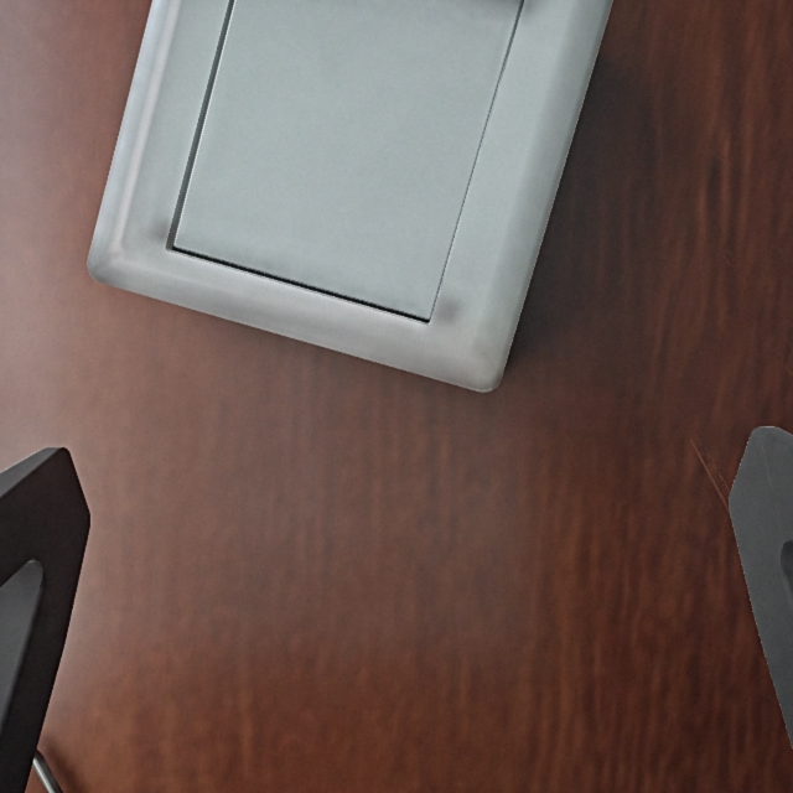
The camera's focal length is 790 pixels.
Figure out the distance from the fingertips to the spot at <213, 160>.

My estimate: 82 millimetres.

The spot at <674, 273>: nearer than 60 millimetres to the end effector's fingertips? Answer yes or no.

no

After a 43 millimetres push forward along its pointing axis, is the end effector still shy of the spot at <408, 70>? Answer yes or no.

yes

